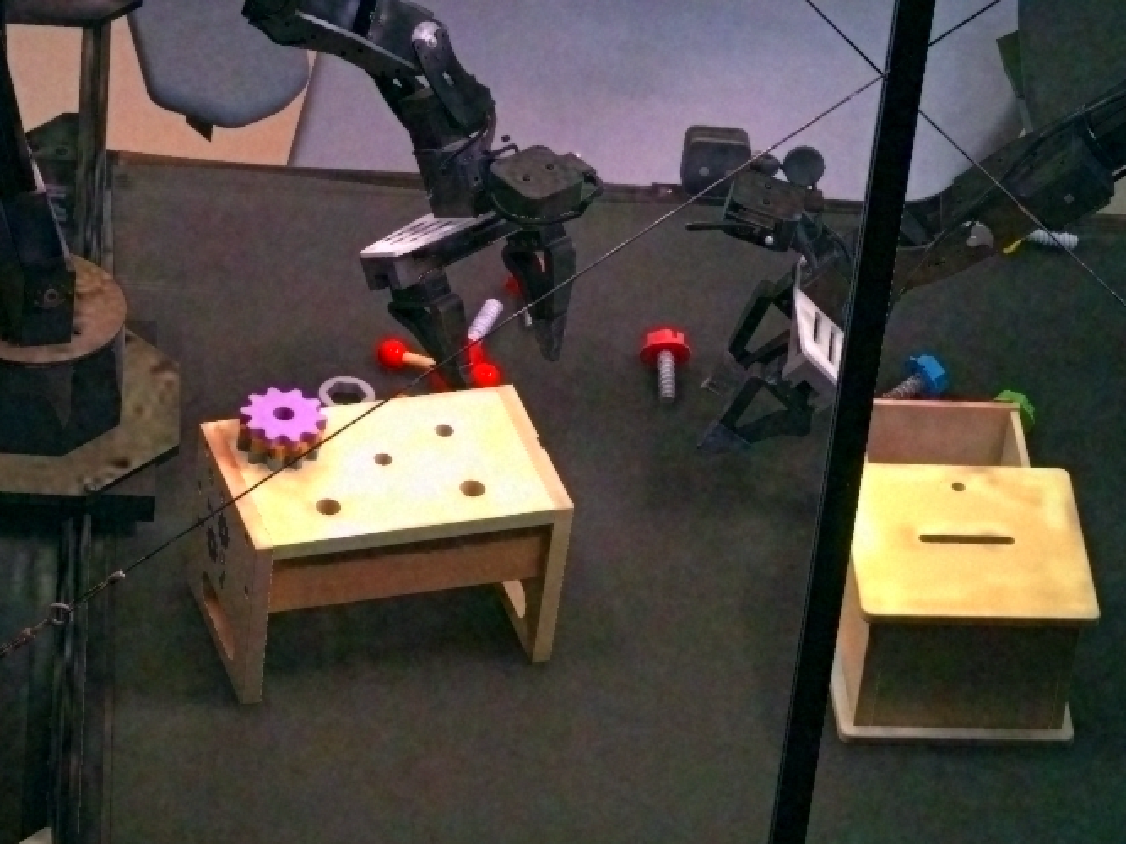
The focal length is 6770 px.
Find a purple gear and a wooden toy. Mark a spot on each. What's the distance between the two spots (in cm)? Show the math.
Purple gear: at (276, 434), depth ≈ 420.3 cm
Wooden toy: at (380, 510), depth ≈ 419.6 cm
Offset in the image plane ≈ 8.0 cm
Depth offset = 420.3 − 419.6 = 0.7 cm
Straight-line distance = √(offset in the image plane² + depth offset²) = √(8.0² + 0.7²) = 8.0 cm
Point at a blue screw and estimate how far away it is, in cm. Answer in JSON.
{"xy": [925, 380], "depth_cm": 451.3}
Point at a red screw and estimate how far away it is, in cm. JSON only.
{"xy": [659, 353], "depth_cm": 451.8}
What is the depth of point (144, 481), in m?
4.347
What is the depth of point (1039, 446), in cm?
450.2
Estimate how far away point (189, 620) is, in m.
4.300
